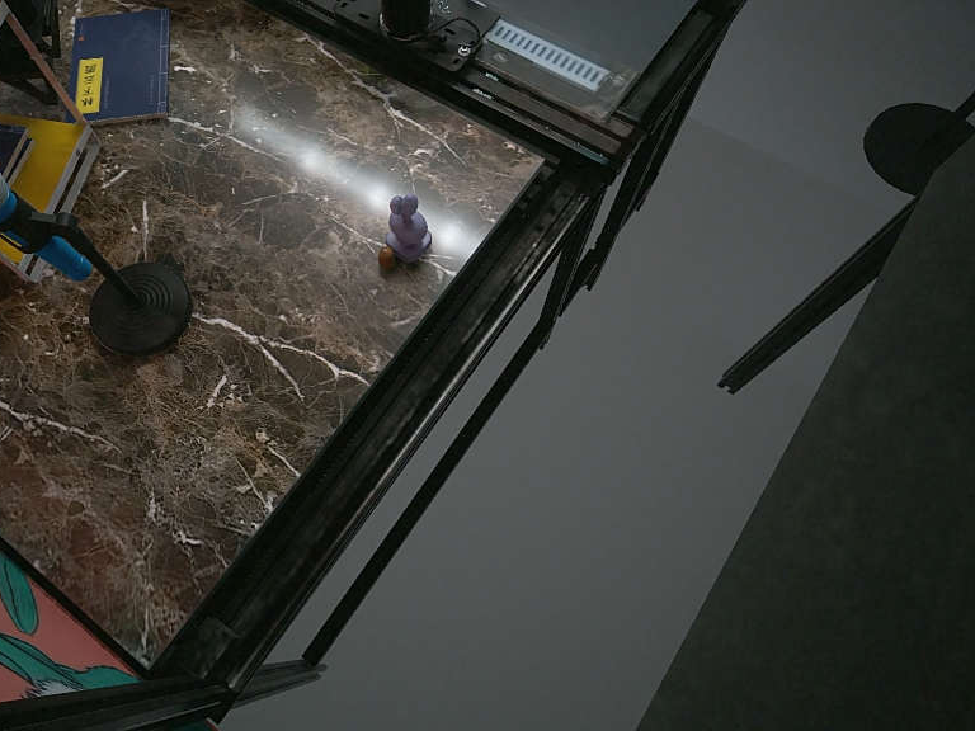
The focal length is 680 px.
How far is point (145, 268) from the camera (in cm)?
77.3
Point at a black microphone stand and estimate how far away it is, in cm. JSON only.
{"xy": [156, 300], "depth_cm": 75.2}
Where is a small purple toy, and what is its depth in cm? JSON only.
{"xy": [404, 230], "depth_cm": 73.6}
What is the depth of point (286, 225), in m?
0.806
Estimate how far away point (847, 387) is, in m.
0.685
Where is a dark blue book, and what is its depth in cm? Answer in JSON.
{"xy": [104, 55], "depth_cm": 90.9}
